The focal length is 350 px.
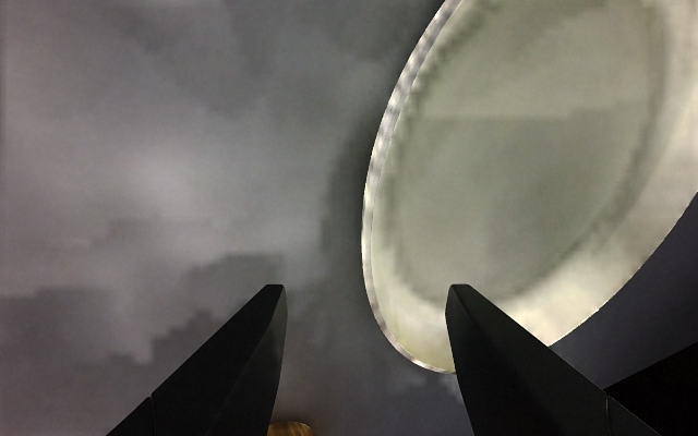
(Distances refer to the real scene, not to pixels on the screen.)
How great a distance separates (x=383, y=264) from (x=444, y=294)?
52 millimetres

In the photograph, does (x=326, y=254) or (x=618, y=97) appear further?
(x=618, y=97)

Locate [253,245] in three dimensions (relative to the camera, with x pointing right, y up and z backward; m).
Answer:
(-0.033, -0.010, -0.119)

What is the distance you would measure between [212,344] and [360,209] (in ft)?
0.27

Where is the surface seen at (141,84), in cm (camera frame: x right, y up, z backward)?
(-5.1, 3.3, -8.7)

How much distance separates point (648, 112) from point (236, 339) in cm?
21.7

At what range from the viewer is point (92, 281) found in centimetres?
10.2

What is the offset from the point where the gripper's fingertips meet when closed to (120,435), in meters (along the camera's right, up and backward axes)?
(-0.032, -0.007, 0.041)

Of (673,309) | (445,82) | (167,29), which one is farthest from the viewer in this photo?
(673,309)

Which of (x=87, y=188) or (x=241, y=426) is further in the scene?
(x=87, y=188)

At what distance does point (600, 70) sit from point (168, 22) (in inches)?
6.41

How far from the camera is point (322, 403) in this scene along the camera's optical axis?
0.17 m

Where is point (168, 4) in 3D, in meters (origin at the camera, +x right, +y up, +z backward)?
(-0.042, 0.050, -0.082)

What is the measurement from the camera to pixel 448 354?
6.36 inches

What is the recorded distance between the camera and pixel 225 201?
4.27 inches

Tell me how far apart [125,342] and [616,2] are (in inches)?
8.54

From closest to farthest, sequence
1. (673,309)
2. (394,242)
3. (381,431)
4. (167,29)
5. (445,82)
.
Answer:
(167,29)
(445,82)
(394,242)
(381,431)
(673,309)

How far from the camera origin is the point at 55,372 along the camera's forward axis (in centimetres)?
11.0

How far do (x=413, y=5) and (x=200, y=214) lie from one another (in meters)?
0.09

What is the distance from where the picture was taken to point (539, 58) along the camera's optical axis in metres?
0.13

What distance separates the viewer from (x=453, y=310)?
3.06 inches

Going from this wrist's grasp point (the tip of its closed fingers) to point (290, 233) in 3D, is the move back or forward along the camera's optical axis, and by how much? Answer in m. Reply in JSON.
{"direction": "forward", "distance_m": 0.040}

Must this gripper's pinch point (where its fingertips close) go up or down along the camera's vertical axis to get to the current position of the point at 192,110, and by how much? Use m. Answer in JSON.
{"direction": "up", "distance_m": 0.049}

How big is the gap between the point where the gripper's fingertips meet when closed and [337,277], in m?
0.06

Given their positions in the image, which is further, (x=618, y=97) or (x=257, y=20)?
(x=618, y=97)

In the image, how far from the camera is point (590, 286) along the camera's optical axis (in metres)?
0.20

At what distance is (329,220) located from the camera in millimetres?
128
